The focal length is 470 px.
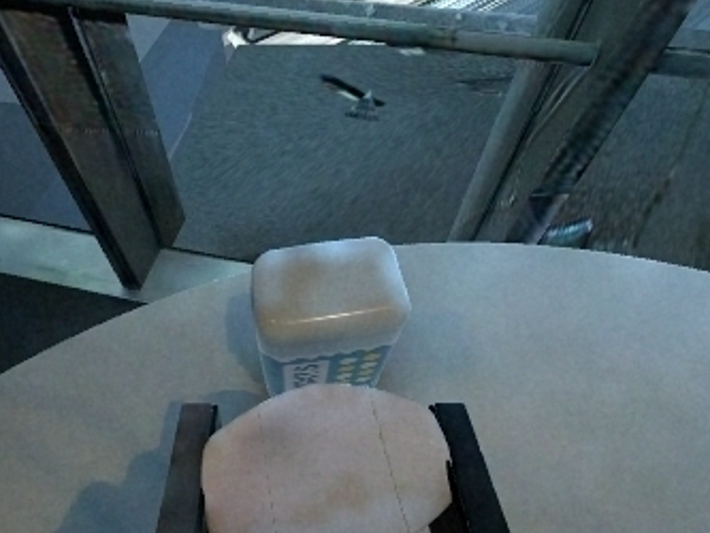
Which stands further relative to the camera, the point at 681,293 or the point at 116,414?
the point at 681,293

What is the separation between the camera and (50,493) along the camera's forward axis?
0.670ft

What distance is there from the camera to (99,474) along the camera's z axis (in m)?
0.212

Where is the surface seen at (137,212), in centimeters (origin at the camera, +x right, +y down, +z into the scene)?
(-65.1, -16.2, 133.2)

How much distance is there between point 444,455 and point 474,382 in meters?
0.183

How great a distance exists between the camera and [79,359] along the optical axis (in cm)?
24.2

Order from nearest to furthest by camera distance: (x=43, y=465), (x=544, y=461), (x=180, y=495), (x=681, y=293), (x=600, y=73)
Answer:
(x=180, y=495) < (x=43, y=465) < (x=544, y=461) < (x=681, y=293) < (x=600, y=73)

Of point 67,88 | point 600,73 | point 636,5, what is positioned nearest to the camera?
point 636,5

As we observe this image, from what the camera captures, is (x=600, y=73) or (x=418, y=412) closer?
(x=418, y=412)

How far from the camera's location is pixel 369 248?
0.185m

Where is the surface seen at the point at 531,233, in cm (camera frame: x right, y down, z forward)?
(33.6, -6.5, 97.8)

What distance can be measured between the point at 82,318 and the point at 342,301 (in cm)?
148.4

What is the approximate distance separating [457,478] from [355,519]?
19 mm

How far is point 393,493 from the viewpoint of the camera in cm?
8.4

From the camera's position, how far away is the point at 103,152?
3.613 ft

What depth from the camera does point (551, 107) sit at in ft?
2.875

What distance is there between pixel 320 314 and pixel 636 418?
0.189 m

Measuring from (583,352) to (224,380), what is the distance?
0.197 metres

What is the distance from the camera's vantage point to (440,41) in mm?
730

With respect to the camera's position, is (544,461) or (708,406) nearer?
(544,461)

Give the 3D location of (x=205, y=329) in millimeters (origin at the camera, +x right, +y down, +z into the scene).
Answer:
(-86, 36, 262)

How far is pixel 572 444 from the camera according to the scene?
251mm

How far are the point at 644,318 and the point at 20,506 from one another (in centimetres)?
34.3
